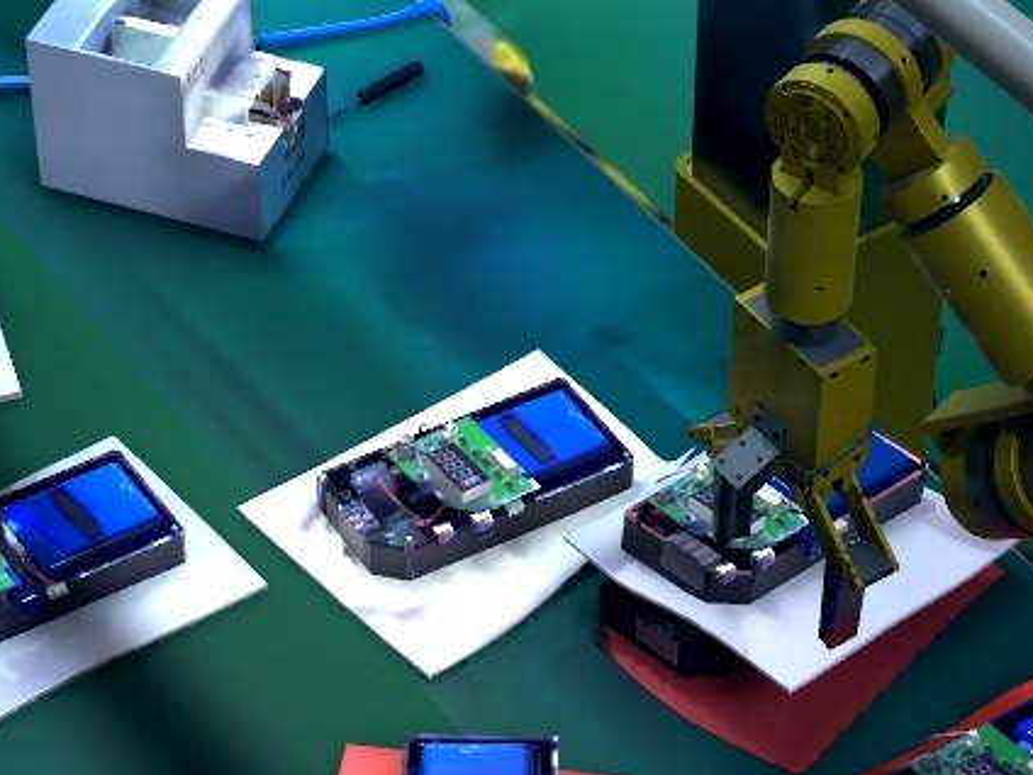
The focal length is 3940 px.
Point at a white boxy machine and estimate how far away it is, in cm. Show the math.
Position in the image: (152, 103)
Opposite edges: (34, 120), (328, 120)
Span in pixels = 328 - 34 = 294 px
True span ≈ 22.3 cm
Depth = focal length * true span / span in pixels = 3940 * 22.3 / 294 = 298.9 cm
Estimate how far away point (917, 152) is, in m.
2.175
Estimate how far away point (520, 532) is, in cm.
269.0
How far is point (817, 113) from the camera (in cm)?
213.7
